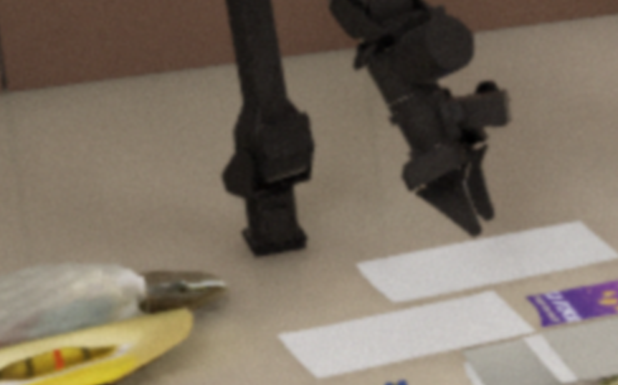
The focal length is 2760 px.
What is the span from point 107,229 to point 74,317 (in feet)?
1.358

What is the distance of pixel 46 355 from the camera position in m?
2.717

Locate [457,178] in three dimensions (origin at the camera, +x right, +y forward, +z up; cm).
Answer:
(14.7, 274.4, 1.4)

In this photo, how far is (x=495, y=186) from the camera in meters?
3.213

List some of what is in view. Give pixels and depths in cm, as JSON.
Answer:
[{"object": "flat grey panel", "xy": [525, 373], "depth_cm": 266.4}]

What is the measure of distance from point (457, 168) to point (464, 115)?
0.069m

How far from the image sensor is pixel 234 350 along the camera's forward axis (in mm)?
2813

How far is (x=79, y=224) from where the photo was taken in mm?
3245

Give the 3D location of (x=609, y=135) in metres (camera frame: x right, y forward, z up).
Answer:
(0.364, 3.346, 0.069)

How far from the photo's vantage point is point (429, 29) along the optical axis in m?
2.712

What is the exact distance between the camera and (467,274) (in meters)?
2.941

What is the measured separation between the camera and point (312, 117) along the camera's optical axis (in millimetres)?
3546

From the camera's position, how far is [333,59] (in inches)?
149.33

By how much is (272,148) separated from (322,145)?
0.428 m

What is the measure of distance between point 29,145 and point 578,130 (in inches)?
28.22
